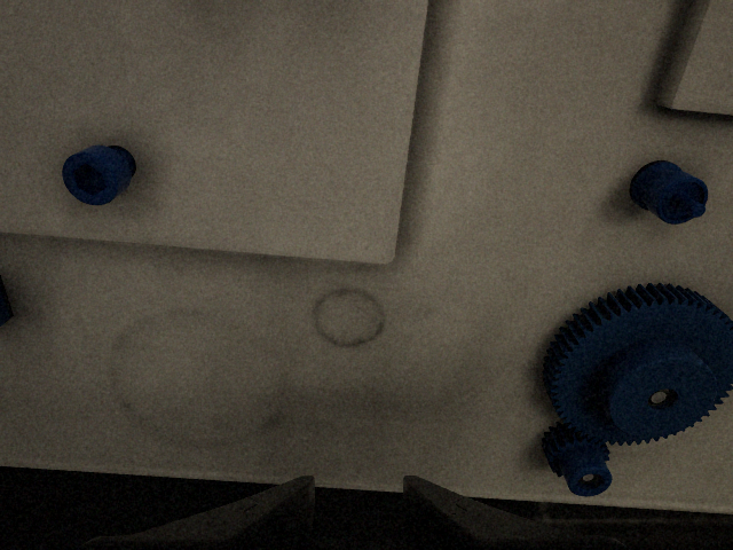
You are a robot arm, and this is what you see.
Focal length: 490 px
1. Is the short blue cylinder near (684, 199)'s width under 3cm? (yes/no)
Yes.
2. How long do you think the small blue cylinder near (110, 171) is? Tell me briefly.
I'd say 1.9cm.
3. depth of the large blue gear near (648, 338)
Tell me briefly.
The large blue gear near (648, 338) sits about 15.7cm away.
